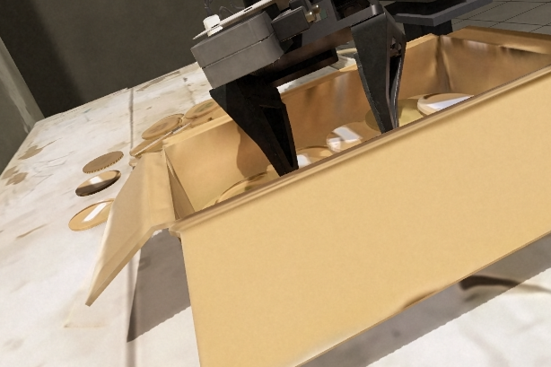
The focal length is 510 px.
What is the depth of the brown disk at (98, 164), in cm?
62.6
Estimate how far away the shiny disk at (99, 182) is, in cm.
56.1
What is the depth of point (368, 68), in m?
0.291
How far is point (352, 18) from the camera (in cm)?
28.4
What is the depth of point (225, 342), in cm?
21.0
